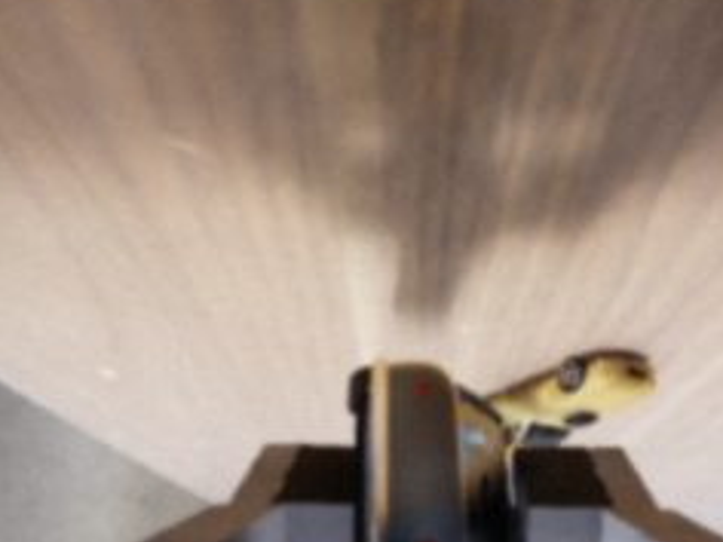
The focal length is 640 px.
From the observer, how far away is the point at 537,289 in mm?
142

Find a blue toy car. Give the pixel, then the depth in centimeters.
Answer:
(415, 411), 6.6 centimeters

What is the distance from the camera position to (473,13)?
0.075 metres

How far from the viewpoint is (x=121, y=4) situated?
0.254ft

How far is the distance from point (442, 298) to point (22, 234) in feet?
0.280

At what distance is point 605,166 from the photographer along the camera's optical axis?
101 mm

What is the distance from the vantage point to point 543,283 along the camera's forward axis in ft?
0.458

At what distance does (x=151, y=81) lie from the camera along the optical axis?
3.49 inches

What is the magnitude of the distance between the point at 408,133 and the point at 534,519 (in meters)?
0.056

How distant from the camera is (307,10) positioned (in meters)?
0.076

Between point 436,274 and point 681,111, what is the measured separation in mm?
63

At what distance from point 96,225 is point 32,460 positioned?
0.811 metres

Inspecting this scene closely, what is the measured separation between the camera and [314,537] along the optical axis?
74mm

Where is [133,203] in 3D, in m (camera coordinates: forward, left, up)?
(0.116, 0.038, 0.013)

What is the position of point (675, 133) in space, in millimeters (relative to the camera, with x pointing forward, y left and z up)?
(92, -50, 22)
